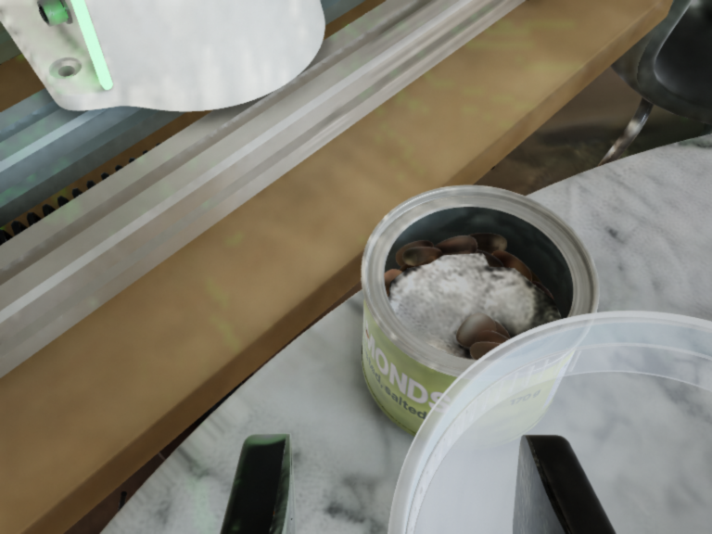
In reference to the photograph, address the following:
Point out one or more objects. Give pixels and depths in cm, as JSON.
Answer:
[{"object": "brown nut", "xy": [422, 253], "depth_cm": 30.0}]

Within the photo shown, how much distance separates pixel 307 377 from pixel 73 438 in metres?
0.108

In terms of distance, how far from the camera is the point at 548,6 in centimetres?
52.4

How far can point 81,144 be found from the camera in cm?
40.6

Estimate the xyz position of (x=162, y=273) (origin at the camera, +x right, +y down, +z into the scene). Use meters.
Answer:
(-0.099, 0.004, 0.386)

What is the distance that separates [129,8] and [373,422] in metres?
0.221

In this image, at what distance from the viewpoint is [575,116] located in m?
1.505

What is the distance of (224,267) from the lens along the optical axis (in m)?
0.389

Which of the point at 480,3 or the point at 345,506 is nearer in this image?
the point at 345,506

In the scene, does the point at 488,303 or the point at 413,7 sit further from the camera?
the point at 413,7

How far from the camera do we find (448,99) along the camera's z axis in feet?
1.531

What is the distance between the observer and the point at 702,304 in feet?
1.123

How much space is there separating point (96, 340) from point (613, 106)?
4.507 feet

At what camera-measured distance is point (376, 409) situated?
0.310m

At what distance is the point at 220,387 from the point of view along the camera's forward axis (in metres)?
0.365

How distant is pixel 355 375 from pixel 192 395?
82mm

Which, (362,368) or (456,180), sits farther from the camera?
(456,180)

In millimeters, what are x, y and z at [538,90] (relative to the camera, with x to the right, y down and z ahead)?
(114, -110, 472)
